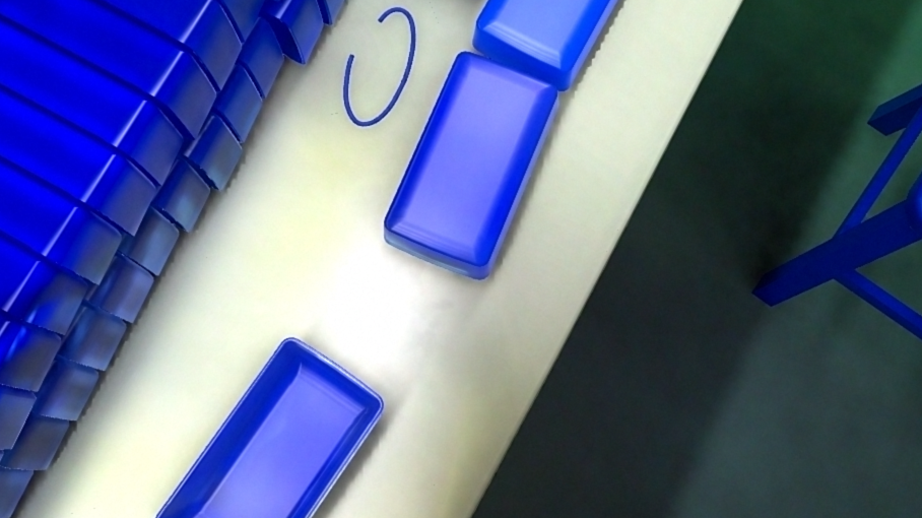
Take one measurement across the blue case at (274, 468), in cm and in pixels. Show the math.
Real size ≈ 7.8 cm
Edges: (219, 429), (321, 502)
Apparent size = √((321 - 219)² + (502 - 429)²) = 125 px
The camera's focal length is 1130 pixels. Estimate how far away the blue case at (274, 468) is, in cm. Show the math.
Depth = focal length · real size / apparent size = 1130 · 7.8 / 125 = 70.5 cm
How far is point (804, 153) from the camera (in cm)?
158.7
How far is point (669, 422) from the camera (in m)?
1.492
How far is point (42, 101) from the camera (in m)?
0.625
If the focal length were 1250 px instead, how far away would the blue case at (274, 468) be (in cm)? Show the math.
Depth = focal length · real size / apparent size = 1250 · 7.8 / 125 = 78.0 cm
